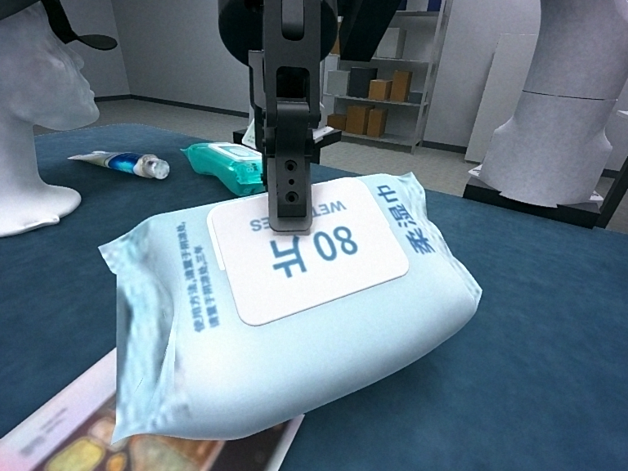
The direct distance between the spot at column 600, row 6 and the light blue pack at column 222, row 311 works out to 511 mm.
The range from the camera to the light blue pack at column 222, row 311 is 143 mm.
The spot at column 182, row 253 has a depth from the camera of 157 mm.
